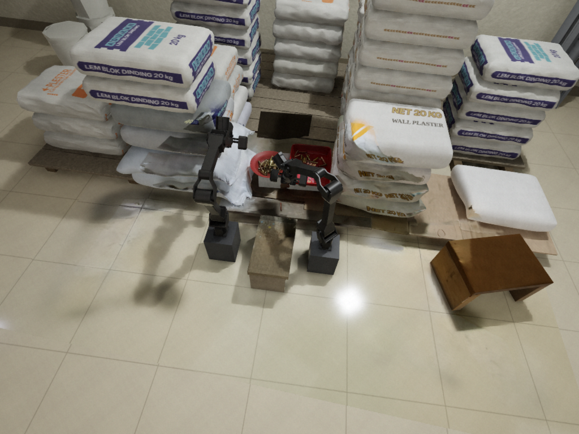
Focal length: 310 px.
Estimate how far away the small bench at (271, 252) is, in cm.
156.3
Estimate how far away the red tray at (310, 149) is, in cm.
189.0
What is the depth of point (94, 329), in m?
1.403
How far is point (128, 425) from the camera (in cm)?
119.7
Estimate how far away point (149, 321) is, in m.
1.435
